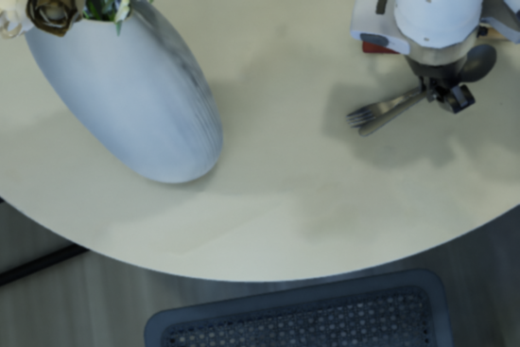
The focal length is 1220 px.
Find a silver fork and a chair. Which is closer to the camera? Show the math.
Silver fork: at (382, 108), depth ~ 152.5 cm
Chair: at (159, 334), depth ~ 181.2 cm
Compare the depths: 152.5 < 181.2
Closer to the camera: silver fork
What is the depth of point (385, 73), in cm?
154.1
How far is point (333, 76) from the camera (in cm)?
155.1
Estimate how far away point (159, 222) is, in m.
1.53
